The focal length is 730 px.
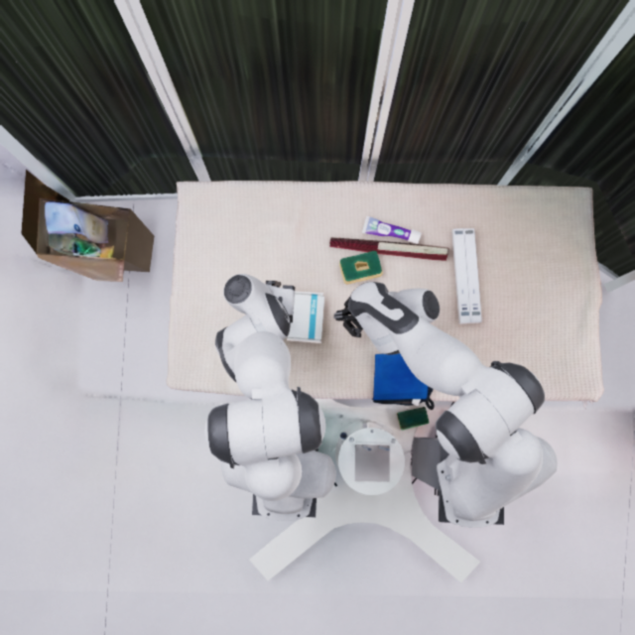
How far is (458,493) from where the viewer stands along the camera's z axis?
1592mm

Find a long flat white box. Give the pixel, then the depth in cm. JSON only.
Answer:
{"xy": [468, 314], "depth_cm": 201.7}

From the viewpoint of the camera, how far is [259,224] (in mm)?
2081

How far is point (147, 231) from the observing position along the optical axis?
270.4cm

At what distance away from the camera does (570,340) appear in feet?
6.66

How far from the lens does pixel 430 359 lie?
1.40 m

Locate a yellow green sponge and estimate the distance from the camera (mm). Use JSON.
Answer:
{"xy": [356, 263], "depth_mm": 2038}

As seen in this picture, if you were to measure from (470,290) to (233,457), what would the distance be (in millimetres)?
974

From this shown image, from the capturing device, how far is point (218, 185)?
6.884 feet

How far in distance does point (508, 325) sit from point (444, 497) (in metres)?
0.51

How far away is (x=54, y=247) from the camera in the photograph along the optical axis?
250.6 centimetres

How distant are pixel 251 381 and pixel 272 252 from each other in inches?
31.30

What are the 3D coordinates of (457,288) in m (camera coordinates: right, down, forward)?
(0.390, -0.081, 2.029)

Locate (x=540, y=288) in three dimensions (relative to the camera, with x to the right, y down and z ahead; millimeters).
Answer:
(626, -82, 2051)

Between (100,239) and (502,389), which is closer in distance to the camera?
(502,389)

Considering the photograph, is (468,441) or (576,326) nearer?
(468,441)

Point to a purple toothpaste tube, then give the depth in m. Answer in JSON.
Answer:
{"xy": [386, 228], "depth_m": 2.055}

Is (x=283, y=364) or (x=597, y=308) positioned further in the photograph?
(x=597, y=308)

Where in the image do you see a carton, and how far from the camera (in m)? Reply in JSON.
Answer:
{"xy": [65, 231], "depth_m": 2.450}

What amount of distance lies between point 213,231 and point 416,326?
0.82 metres

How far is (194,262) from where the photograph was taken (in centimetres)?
206.6
